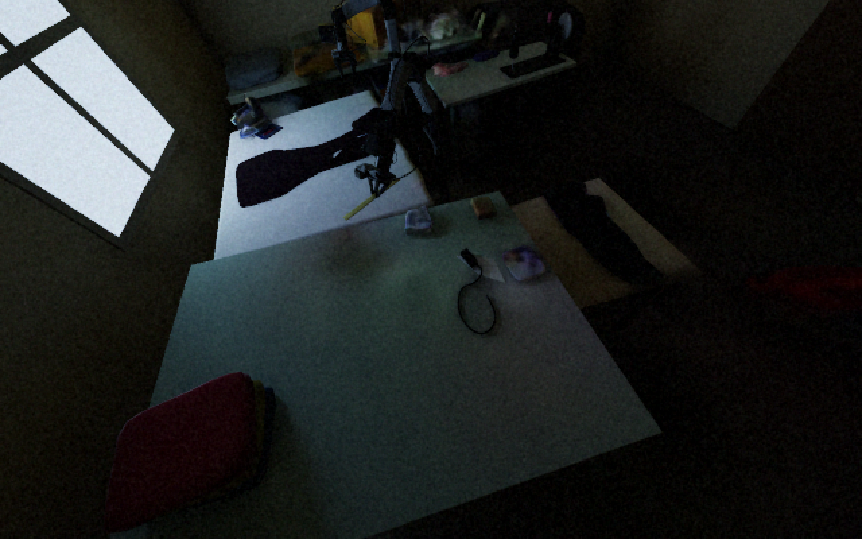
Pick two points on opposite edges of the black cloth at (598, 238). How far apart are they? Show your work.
True size ≈ 16.5 cm
Edges: (586, 249), (616, 224)
Size in the image = √((616 − 586)² + (249 − 224)²) = 39 px
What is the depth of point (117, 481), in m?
0.615
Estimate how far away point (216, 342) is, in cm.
91.2
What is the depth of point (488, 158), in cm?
265.0
